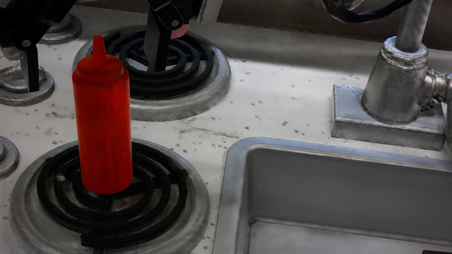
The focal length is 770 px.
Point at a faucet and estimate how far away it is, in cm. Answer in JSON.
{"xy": [412, 43], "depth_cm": 57.6}
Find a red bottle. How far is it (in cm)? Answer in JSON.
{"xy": [108, 163], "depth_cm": 49.2}
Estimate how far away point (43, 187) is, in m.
0.512
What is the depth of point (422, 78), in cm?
58.9
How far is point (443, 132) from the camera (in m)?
0.602
